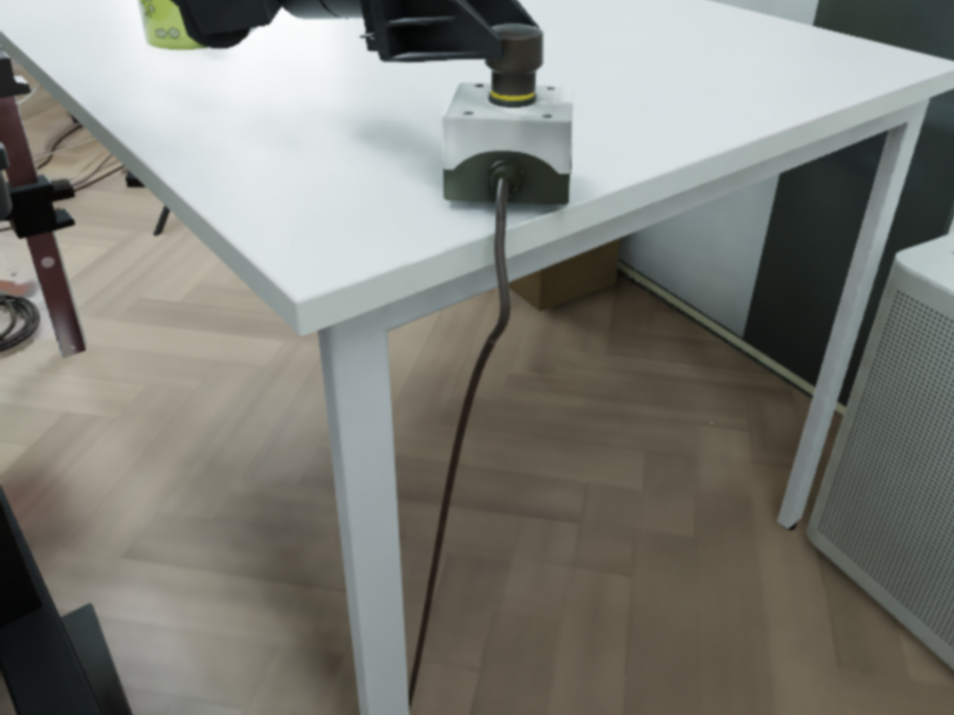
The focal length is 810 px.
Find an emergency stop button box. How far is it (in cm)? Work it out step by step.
Position in the image: (492, 135)
Opposite edges: (506, 179), (510, 23)
Size in pixels = sqrt((510 - 506)^2 + (179 - 23)^2) = 156 px
True size: about 9.6 cm
Depth = focal length * true size / size in pixels = 810 * 9.6 / 156 = 49.8 cm
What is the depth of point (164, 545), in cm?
117.5
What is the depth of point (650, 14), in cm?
103.1
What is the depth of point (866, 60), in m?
0.89
